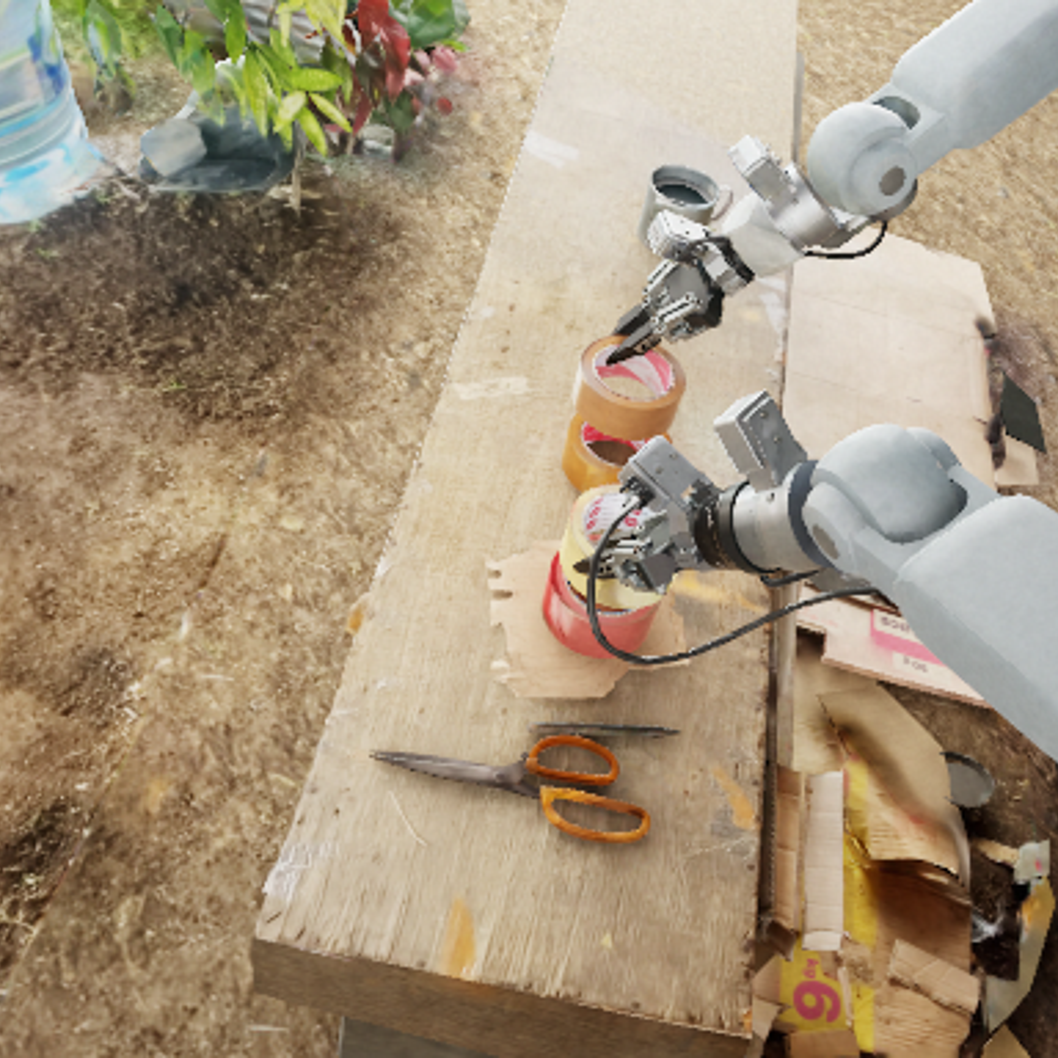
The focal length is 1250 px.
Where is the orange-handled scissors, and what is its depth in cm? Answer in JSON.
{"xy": [494, 775], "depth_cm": 99.4}
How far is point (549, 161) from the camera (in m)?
1.605
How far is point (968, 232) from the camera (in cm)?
223.4
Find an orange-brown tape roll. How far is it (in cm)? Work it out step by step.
Location: (593, 395)
Endpoints: (576, 376), (680, 402)
Span in pixels = √((680 − 576)² + (402 − 376)²) = 107 px
Real span ≈ 10.1 cm
Distance = focal length × real span ÷ span in pixels = 1250 × 10.1 ÷ 107 = 118.0 cm
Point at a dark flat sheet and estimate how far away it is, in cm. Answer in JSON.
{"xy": [1012, 403], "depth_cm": 192.4}
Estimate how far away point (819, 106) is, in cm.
242.8
